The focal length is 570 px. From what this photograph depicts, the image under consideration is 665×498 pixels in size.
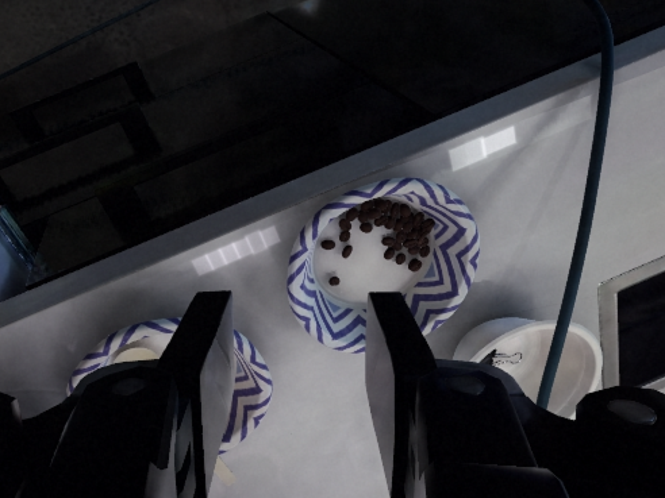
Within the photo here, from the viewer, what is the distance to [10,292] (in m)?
0.490

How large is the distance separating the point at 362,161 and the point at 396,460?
0.373 meters

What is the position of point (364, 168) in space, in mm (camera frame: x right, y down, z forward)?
(24, -61, 434)

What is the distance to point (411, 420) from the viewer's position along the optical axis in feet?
0.260

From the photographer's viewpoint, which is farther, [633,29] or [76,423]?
[633,29]

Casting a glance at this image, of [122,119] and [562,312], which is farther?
[122,119]

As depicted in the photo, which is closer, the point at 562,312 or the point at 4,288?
the point at 562,312

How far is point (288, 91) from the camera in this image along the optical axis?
65.5 centimetres

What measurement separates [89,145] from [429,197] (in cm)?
50.6

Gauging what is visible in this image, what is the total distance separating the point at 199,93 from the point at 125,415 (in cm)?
75.5

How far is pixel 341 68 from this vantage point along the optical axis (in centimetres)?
66.5

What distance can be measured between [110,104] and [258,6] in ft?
1.408

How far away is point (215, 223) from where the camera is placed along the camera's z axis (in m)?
0.433

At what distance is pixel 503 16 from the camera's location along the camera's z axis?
62.9 centimetres

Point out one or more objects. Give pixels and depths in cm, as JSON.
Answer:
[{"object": "patterned paper bowl", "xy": [349, 298], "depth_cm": 47.4}]

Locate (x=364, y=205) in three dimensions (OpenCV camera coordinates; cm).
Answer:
(2.3, -3.2, 42.9)

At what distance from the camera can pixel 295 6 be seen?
3.468 ft

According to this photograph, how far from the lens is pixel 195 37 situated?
1.145m
